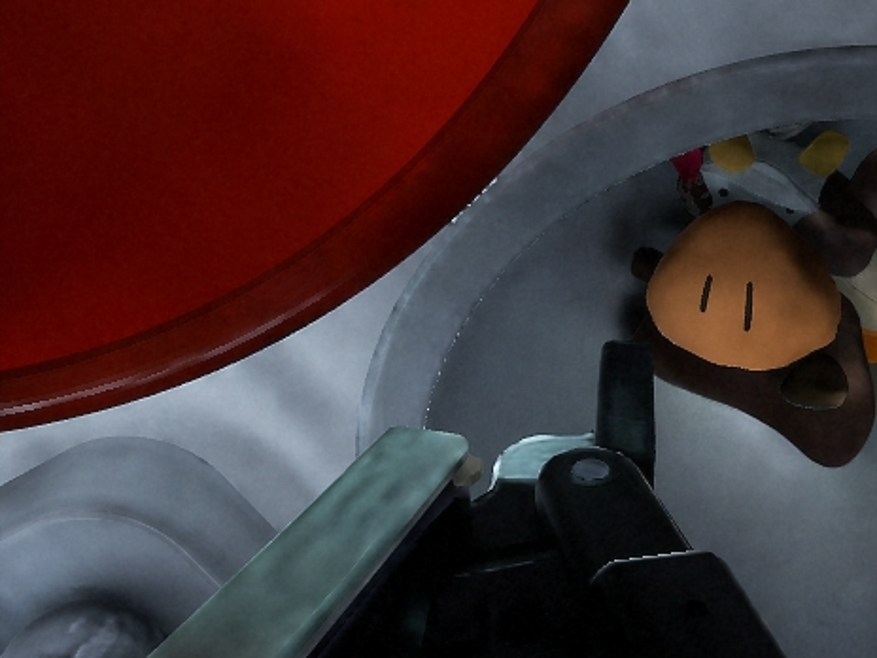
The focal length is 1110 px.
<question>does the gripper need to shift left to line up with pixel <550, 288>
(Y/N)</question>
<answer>Y</answer>
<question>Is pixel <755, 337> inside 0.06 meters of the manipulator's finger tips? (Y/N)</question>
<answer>Y</answer>
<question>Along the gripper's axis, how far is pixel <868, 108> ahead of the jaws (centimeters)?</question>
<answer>~0.8 centimeters</answer>
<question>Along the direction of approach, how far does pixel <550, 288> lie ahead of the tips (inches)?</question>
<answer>~2.5 inches</answer>
